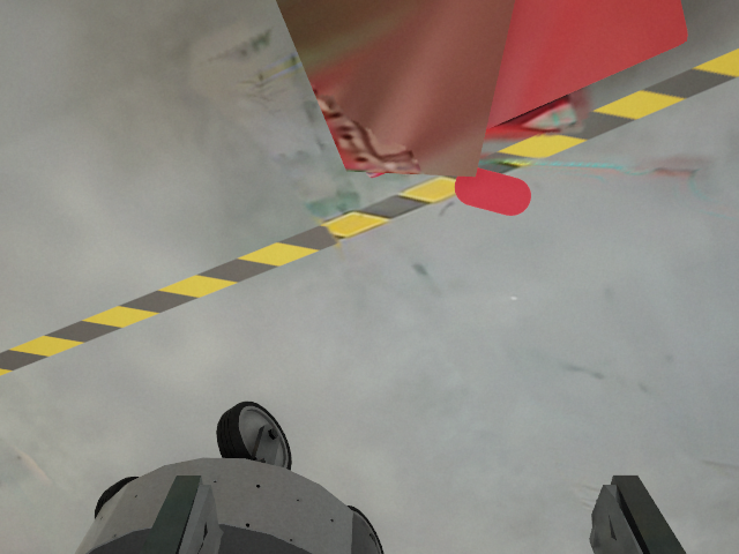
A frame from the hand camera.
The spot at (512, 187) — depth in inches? 21.9
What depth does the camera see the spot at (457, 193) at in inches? 22.5
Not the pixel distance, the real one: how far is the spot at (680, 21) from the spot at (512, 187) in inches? 7.8
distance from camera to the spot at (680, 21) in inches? 19.9
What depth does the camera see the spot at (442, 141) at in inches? 21.0
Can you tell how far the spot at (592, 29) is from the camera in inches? 20.0
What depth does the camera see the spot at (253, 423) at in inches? 42.7
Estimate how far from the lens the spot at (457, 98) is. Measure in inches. 20.5
